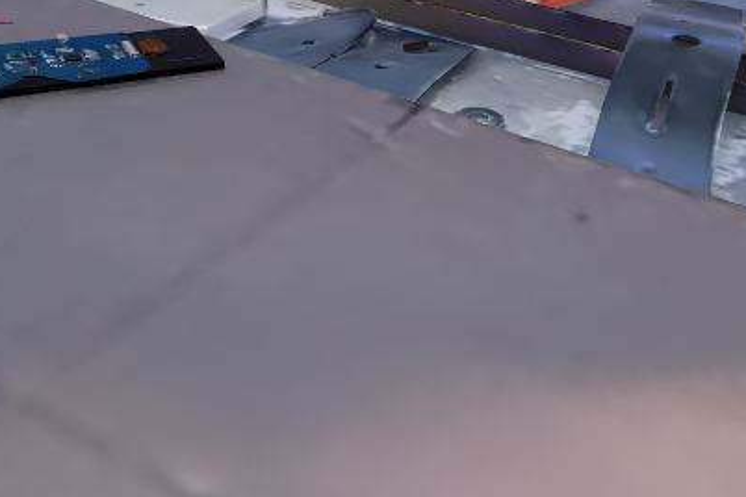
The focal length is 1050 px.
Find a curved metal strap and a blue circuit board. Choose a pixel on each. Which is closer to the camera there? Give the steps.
Curved metal strap: pixel (696, 147), depth ≈ 65.7 cm
Blue circuit board: pixel (138, 54), depth ≈ 59.6 cm
Comparison: 59.6 < 65.7
Closer: blue circuit board
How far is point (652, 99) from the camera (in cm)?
69.1
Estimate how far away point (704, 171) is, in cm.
63.9
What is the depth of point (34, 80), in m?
0.564
